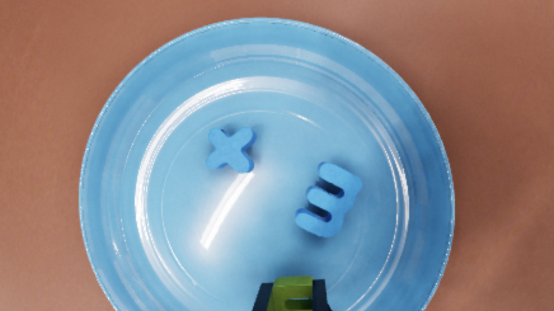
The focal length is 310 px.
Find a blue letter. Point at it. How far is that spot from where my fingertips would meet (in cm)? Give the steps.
Where the fingertips would meet: at (295, 297), depth ≈ 16.2 cm
Blue letter: at (341, 177), depth ≈ 15.2 cm
Forward = object depth − fingertip depth = 15.2 − 16.2 = -1.0 cm
Right of the fingertips ≈ 2.3 cm
Down from the fingertips ≈ -6.4 cm
Distance = √(forward² + right² + down²) = √((-1.0)² + 2.3² + (-6.4)²) = 6.9 cm
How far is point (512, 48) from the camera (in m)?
0.156
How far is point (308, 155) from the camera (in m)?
0.162
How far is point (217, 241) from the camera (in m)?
0.169
